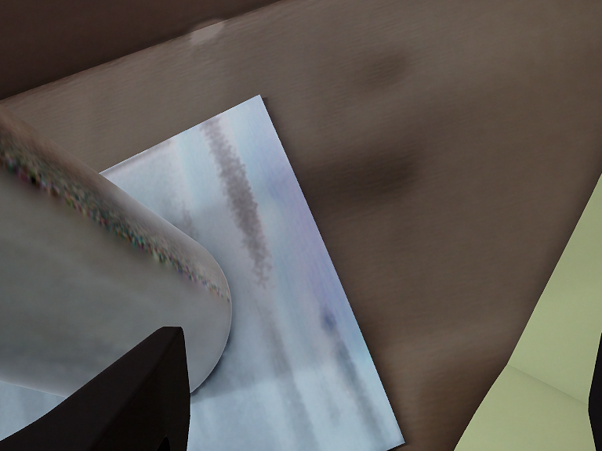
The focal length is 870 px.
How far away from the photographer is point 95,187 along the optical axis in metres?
0.230

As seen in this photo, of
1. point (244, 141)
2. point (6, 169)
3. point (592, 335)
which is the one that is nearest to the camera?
point (6, 169)

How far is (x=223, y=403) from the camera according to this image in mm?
296

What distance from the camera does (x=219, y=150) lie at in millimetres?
327

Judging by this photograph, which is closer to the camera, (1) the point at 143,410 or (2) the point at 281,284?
(1) the point at 143,410

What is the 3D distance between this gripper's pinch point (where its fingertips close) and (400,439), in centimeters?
16.5

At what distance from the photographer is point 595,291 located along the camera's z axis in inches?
10.40

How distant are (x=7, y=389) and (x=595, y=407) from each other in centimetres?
25.9

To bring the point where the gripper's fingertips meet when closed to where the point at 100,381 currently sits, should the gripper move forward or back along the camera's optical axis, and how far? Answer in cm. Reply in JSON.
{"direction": "back", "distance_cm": 2.5}

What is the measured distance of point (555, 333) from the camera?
0.266 metres

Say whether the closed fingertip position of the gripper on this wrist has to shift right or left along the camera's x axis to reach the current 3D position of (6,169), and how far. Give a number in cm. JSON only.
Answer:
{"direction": "left", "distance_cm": 7.5}

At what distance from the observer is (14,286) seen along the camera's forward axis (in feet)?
0.649

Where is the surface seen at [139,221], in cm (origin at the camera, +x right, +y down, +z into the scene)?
(-4.6, -0.1, 25.0)

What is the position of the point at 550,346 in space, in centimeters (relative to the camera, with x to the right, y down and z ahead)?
(7.6, 3.7, 26.5)

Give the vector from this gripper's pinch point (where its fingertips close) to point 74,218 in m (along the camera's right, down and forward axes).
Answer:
(-0.067, -0.020, 0.097)

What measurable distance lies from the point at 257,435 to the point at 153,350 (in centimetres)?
19.5

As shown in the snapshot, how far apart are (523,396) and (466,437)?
0.070 ft

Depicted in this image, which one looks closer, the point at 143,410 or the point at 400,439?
the point at 143,410

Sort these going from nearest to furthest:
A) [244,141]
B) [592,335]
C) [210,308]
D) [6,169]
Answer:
[6,169], [592,335], [210,308], [244,141]

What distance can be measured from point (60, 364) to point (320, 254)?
0.102 m

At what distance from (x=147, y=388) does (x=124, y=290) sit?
0.483 feet

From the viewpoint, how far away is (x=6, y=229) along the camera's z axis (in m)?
0.190

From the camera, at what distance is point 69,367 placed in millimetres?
237

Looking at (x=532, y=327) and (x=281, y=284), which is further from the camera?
(x=281, y=284)

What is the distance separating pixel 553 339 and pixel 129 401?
204 mm

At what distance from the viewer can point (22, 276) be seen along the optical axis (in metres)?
0.199

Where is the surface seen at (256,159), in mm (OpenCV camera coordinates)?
(-16, -24, 321)
